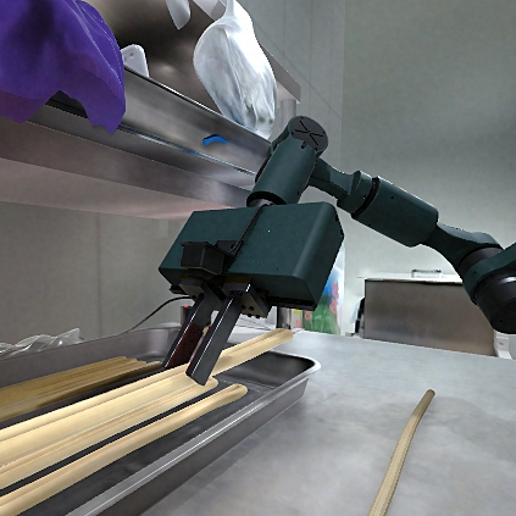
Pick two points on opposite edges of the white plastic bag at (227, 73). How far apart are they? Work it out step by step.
Physical span: about 10.2 cm
Endpoints: (203, 84), (265, 58)
Span in pixels = sqrt((265 - 203)^2 + (84 - 58)^2) = 67 px
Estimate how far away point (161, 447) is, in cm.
32.0
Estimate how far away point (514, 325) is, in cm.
38.1
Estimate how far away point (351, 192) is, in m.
0.412
